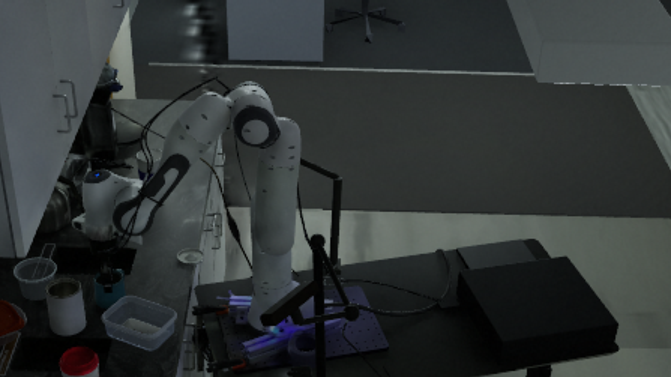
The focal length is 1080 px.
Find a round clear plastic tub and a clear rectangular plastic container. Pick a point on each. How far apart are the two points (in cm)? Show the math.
Round clear plastic tub: at (33, 290), depth ≈ 302.4 cm
Clear rectangular plastic container: at (140, 319), depth ≈ 299.1 cm
Offset across the image ≈ 31.5 cm
Depth offset = 302.4 − 299.1 = 3.3 cm
Distance = √(offset across the image² + depth offset²) = √(31.5² + 3.3²) = 31.7 cm
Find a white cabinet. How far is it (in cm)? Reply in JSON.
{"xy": [21, 129], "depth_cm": 236.5}
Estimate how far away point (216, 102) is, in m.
2.684
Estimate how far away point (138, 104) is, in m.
4.096
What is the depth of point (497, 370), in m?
3.059
